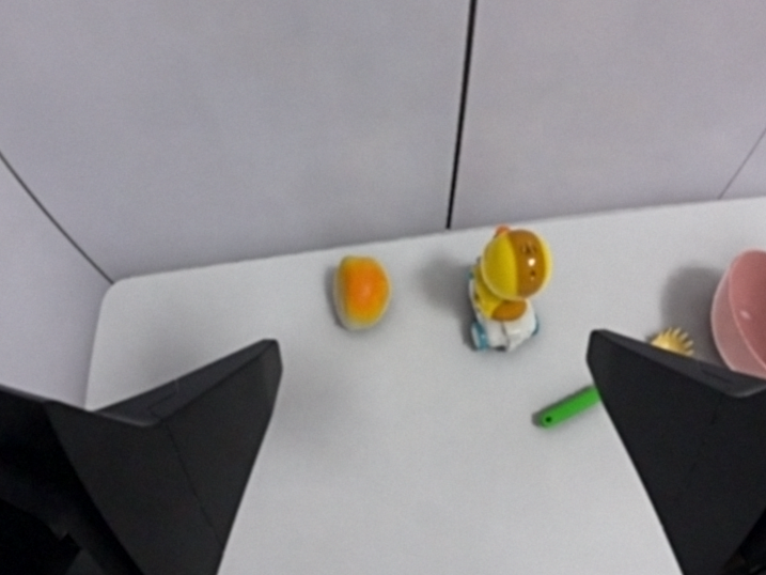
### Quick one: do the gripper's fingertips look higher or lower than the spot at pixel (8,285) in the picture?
lower

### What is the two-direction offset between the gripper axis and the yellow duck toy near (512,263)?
6.5 centimetres right; 2.3 centimetres down

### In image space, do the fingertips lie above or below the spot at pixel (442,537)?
above

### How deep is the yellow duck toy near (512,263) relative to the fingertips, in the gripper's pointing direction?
16.4 centimetres

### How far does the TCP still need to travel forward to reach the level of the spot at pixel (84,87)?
14.2 centimetres

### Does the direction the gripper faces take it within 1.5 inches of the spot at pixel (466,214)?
no

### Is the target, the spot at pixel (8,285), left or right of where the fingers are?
left

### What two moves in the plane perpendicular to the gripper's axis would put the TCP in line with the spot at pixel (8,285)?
35.7 centimetres left; 3.4 centimetres down

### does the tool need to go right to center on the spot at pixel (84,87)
no

